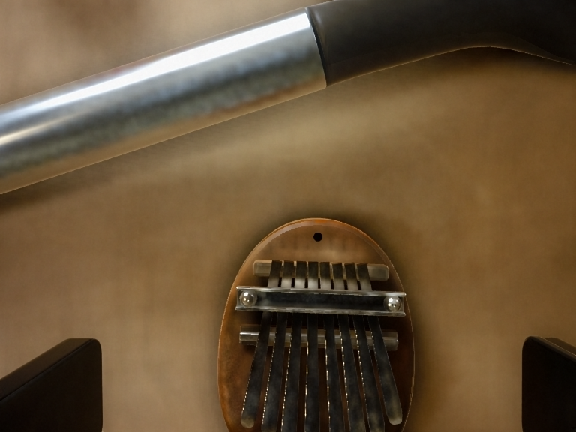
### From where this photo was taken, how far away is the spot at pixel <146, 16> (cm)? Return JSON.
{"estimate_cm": 14.0}

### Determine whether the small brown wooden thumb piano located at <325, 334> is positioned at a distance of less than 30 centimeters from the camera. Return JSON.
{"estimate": true}

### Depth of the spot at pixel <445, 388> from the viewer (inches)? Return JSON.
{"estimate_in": 5.5}

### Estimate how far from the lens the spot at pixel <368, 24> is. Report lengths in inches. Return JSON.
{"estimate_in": 4.2}

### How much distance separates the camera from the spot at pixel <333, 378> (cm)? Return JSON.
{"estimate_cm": 11.7}

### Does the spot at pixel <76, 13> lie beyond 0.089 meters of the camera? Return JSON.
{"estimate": true}

